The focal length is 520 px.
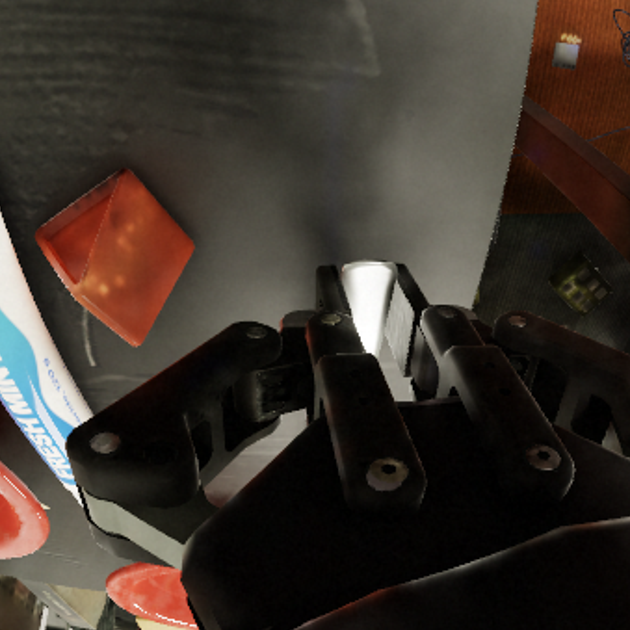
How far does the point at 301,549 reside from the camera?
6.9 centimetres

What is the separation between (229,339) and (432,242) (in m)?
0.103

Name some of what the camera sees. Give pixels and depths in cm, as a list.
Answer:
- orange red block (119,275): 15.3 cm

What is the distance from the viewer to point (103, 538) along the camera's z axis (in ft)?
0.287

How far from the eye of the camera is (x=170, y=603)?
0.346 meters

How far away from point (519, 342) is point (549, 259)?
116.5 centimetres

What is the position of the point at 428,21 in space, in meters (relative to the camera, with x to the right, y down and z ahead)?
(0.036, -0.087, 0.136)

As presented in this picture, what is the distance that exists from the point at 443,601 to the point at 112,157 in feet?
0.519

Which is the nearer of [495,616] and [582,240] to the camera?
[495,616]

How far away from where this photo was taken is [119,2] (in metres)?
0.122

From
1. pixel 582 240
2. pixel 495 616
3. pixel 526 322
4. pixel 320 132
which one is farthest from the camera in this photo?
pixel 582 240

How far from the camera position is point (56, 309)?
196 millimetres

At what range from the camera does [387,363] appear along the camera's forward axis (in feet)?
0.764

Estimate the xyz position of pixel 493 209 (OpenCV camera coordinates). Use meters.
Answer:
(0.067, -0.038, 0.184)

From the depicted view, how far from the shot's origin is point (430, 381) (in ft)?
0.439

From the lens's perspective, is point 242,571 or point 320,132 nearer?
point 242,571

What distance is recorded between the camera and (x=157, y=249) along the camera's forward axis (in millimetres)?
165

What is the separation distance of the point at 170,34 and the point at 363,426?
12.0cm
